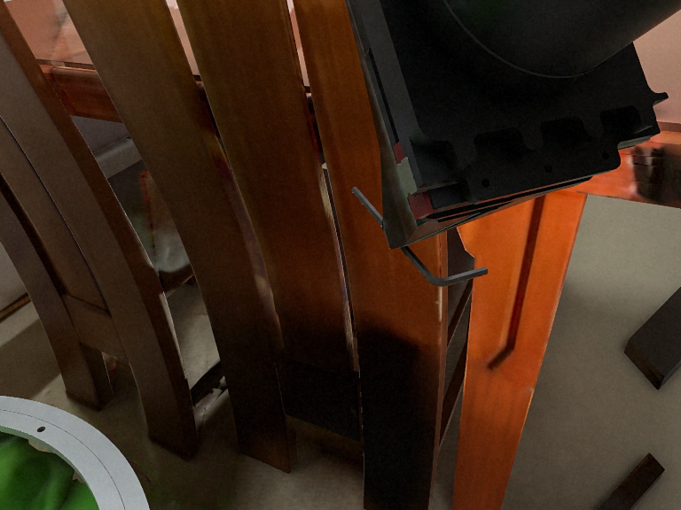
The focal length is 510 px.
Between the spot at pixel (435, 11) and the thin bent rod near (419, 264), how much farther out is the latter?
3.6 inches.
Along the viewing direction, how far away is the spot at pixel (204, 128)?
19.8 inches.
Can you tell how far the dark batten near (649, 478) is from the camera?
31.6 inches.
